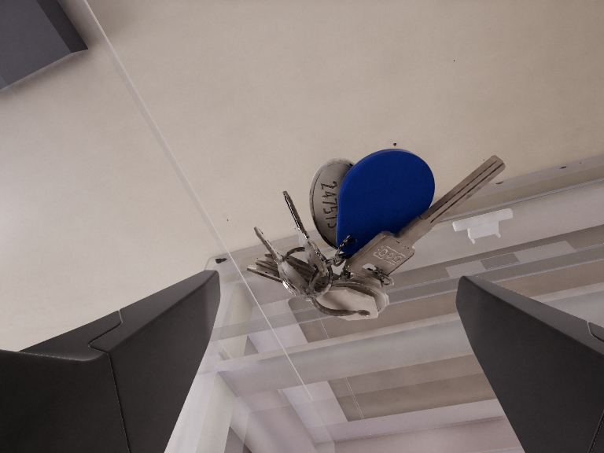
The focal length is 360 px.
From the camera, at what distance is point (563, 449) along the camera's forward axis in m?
0.07

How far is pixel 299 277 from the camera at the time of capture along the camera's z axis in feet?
0.42

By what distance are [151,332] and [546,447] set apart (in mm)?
83

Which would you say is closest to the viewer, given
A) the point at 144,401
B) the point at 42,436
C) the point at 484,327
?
the point at 42,436

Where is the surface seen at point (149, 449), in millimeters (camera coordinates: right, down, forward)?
(-31, 45, 73)

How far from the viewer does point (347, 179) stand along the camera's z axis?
0.373 feet

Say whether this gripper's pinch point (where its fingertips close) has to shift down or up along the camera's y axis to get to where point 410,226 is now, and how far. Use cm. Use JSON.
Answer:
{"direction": "up", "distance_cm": 1.9}

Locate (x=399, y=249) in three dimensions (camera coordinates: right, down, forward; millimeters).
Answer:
(35, 8, 128)

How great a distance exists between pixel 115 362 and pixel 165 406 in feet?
0.08

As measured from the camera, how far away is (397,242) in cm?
12.3

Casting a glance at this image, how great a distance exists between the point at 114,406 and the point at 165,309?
0.068 feet

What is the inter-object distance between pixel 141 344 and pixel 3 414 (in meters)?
0.03

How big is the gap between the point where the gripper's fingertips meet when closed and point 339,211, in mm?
26

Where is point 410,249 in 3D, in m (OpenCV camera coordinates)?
(0.040, 0.009, 0.131)

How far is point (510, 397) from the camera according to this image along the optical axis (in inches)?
3.25

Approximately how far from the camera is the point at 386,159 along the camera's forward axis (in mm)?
111

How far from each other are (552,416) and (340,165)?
8.2 centimetres

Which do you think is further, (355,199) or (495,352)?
(355,199)

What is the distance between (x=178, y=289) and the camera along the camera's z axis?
3.51 inches

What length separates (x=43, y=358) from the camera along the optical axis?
0.151 ft

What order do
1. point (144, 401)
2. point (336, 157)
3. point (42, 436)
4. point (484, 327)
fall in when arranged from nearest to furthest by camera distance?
point (42, 436) < point (144, 401) < point (484, 327) < point (336, 157)

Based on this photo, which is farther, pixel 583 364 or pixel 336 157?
pixel 336 157

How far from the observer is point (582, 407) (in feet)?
0.21

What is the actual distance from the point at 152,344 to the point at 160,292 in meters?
0.02

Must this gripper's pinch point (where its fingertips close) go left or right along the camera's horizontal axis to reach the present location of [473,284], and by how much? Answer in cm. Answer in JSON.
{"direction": "right", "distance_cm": 3.6}

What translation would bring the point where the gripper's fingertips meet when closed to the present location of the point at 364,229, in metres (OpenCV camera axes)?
(0.011, -0.018, 0.014)
